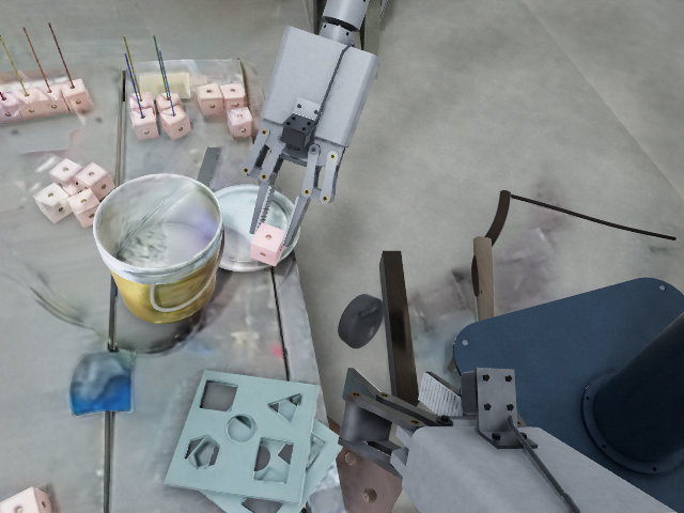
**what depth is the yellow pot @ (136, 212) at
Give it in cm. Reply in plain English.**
Close to 64.6 cm.

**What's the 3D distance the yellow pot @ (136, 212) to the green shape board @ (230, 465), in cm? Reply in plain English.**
The distance is about 28.7 cm.

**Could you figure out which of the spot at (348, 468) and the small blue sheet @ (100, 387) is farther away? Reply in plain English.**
The spot at (348, 468) lies farther out.

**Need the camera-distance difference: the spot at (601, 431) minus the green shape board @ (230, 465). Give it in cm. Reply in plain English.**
47.1 cm farther.

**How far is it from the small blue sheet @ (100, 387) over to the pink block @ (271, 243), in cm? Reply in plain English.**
23.0 cm

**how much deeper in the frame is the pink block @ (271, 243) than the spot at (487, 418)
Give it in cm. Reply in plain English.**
That's about 29.2 cm.

